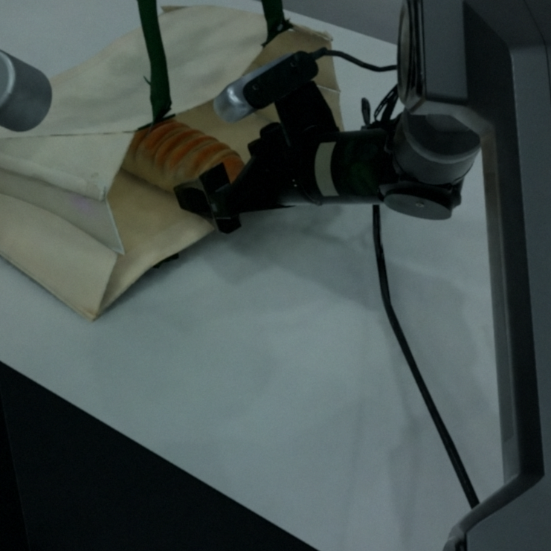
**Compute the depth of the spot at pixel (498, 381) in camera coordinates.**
around 43.8 cm

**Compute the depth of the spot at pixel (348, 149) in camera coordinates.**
around 79.7 cm

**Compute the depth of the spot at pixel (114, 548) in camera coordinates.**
around 59.0 cm

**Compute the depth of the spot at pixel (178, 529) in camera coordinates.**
around 60.1 cm

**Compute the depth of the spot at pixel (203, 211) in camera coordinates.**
around 89.1 cm

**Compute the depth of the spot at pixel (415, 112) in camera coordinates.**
around 52.1 cm

